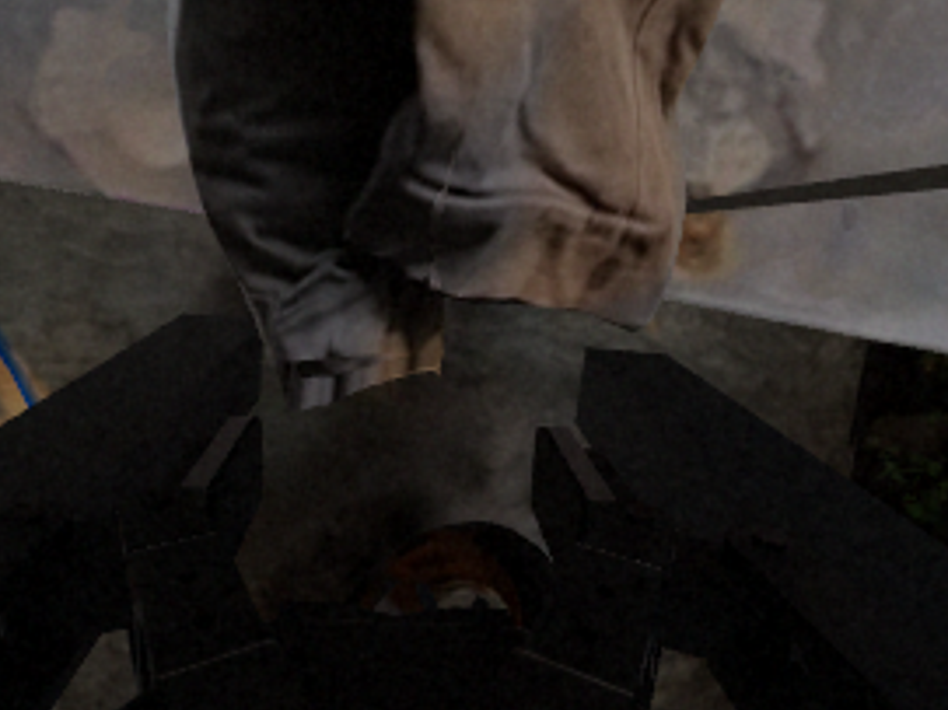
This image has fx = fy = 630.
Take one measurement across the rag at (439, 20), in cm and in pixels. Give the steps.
Real size ≈ 15.1 cm
Edges: (167, 20), (717, 20)
Apparent size = 717 - 167 = 550 px
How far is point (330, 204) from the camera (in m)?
0.159
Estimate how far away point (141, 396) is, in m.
0.702
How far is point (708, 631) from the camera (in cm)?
10.0
